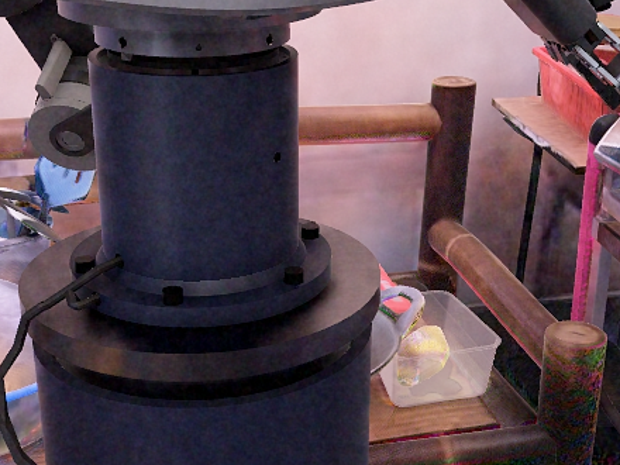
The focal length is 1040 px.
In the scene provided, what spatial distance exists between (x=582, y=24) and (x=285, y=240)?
0.459 meters

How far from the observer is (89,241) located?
0.558 meters

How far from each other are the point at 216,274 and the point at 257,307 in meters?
0.026

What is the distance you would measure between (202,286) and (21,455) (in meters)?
0.115

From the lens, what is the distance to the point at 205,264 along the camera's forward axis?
49.2 cm

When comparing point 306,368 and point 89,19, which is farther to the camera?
point 306,368

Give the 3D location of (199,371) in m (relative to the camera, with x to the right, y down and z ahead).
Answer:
(-0.049, 0.062, 0.464)

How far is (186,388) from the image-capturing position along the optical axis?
48.3cm

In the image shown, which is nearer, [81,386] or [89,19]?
[89,19]

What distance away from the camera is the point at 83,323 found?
1.605 feet

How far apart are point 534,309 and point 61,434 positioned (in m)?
0.844

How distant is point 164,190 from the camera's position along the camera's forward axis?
0.480 m

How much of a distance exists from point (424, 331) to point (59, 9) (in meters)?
0.924

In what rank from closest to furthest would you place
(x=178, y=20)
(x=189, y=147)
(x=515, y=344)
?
(x=178, y=20)
(x=189, y=147)
(x=515, y=344)

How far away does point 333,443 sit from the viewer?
51.9 cm

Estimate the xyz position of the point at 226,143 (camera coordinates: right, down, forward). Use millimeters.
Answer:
(-38, -41, 474)

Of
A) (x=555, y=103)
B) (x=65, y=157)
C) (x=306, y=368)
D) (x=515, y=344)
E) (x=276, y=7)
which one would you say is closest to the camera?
(x=276, y=7)

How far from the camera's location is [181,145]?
47.1cm

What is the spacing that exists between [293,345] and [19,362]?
767 mm

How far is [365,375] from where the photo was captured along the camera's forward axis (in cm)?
54.0

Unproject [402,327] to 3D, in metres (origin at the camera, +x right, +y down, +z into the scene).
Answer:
(0.108, 0.112, 1.219)

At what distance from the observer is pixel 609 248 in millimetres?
1134

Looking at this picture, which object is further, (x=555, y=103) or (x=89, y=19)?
(x=555, y=103)
